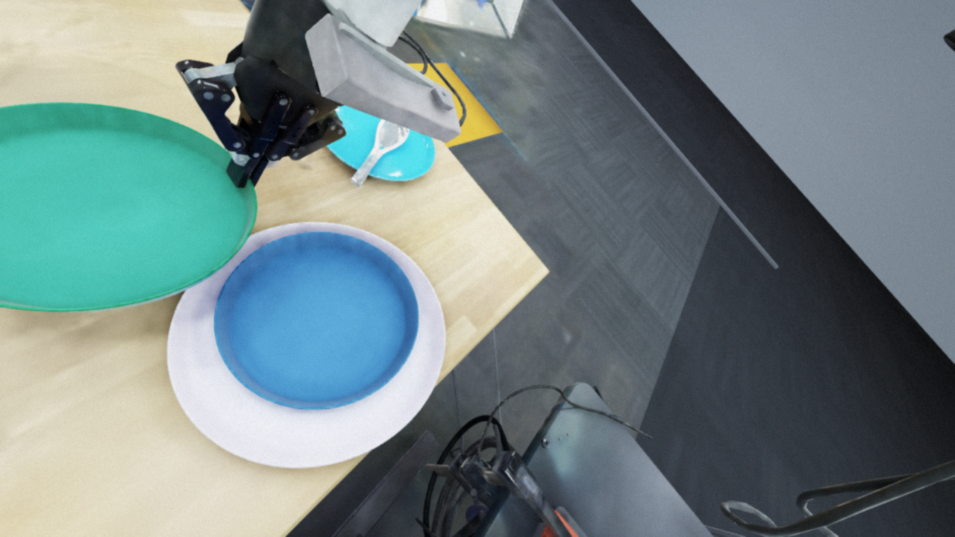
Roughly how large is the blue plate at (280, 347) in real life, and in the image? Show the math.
Actual size ≈ 18.4 cm
Edges: (316, 232), (316, 409)
Apparent size = 409 - 232 = 177 px
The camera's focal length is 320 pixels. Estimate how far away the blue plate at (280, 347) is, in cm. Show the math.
Depth = focal length × actual size / apparent size = 320 × 18.4 / 177 = 33.3 cm
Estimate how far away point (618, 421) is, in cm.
40.6
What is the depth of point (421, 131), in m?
0.247
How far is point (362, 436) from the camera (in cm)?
30.3
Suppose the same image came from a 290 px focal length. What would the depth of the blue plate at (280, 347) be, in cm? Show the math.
Depth = focal length × actual size / apparent size = 290 × 18.4 / 177 = 30.1 cm
